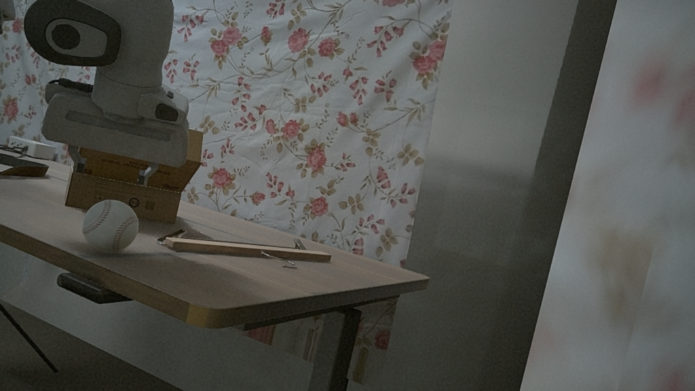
The wooden hanger at [172, 239] is at a depth of 96 cm.
The dark belt at [28, 166] appears at a camera distance of 139 cm.
Between the spot at pixel [535, 182] and the white ball at [103, 235], the greater distance from the camera belongs to the spot at pixel [535, 182].
The 3D distance between the white ball at [103, 235] and the wooden hanger at [172, 239] comes to 17 cm.
